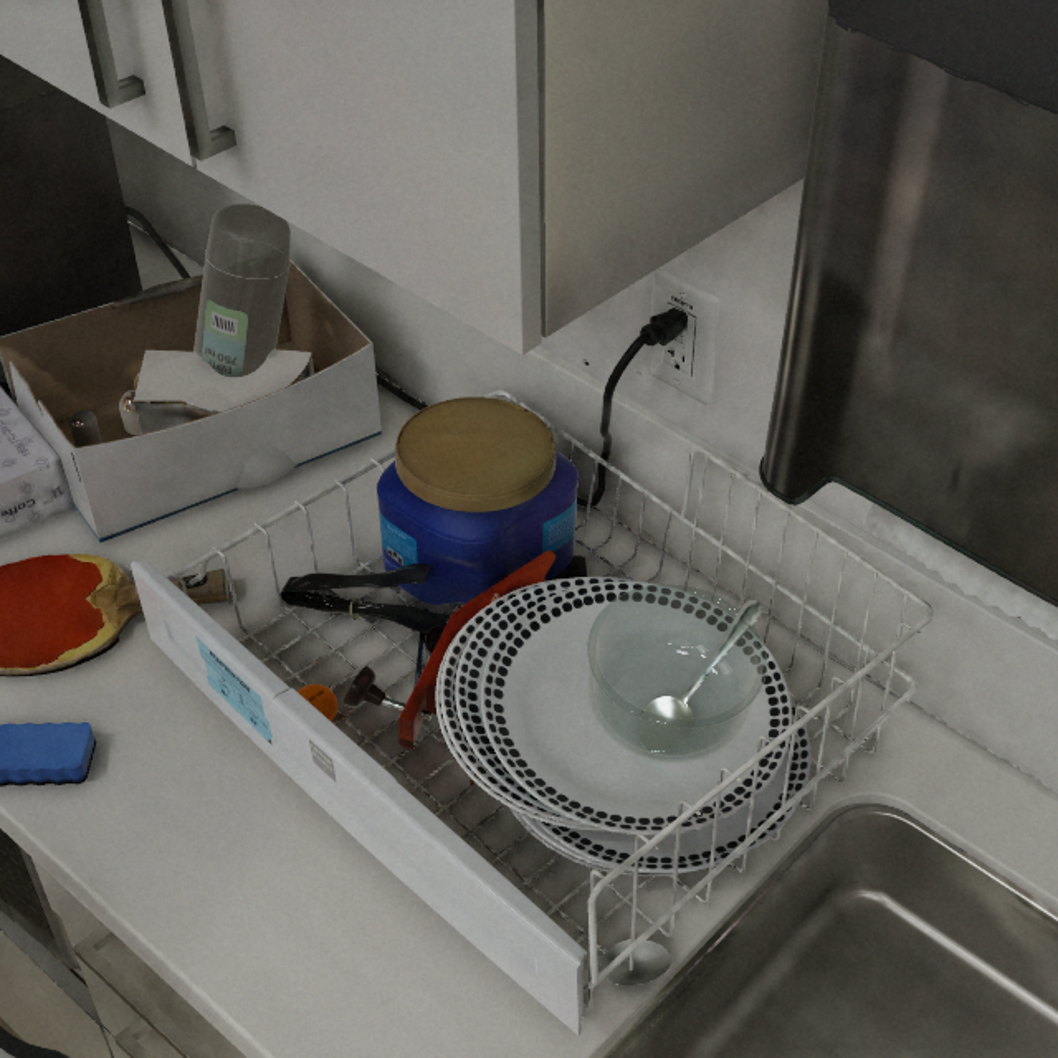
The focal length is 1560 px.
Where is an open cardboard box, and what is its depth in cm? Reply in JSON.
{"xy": [305, 402], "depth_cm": 158.8}
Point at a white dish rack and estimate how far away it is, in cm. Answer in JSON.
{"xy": [275, 718], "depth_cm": 126.3}
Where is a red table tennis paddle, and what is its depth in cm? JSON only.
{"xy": [14, 635], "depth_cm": 143.9}
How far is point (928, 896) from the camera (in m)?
1.421
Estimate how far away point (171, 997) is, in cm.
134.9
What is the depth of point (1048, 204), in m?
0.871
